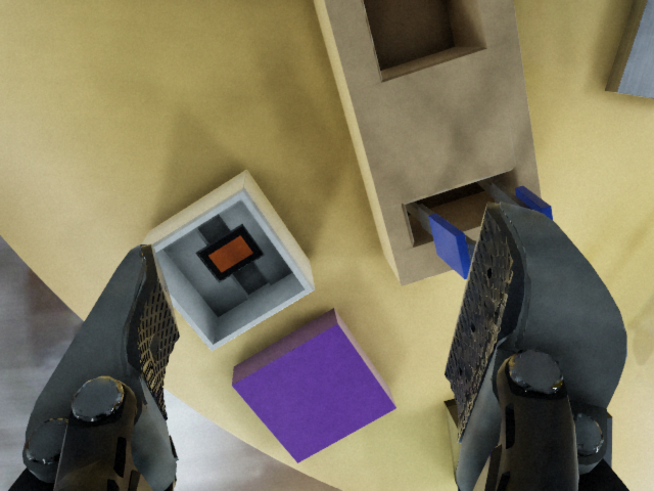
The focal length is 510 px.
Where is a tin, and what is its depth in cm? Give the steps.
Pixel: (284, 278)
Opposite edges: (191, 204), (264, 319)
Size in the image = √((264 − 191)² + (319 − 204)²) = 136 px
Actual size ≈ 6.4 cm
Distance = focal length × actual size ÷ size in the image = 510 × 6.4 ÷ 136 = 24.0 cm
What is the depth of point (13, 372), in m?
1.10
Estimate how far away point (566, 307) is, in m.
0.08
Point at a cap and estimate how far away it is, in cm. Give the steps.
Pixel: (316, 376)
Opposite edges: (260, 419), (367, 356)
Size in the image = √((367 − 260)² + (419 − 356)²) = 124 px
Actual size ≈ 6.8 cm
Distance = focal length × actual size ÷ size in the image = 510 × 6.8 ÷ 124 = 28.0 cm
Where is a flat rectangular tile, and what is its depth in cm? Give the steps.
Pixel: (230, 256)
Opposite edges: (208, 266), (253, 238)
Size in the image = √((253 − 208)² + (266 − 238)²) = 53 px
Actual size ≈ 2.6 cm
Distance = focal length × actual size ÷ size in the image = 510 × 2.6 ÷ 53 = 25.0 cm
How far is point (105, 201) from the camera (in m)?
0.25
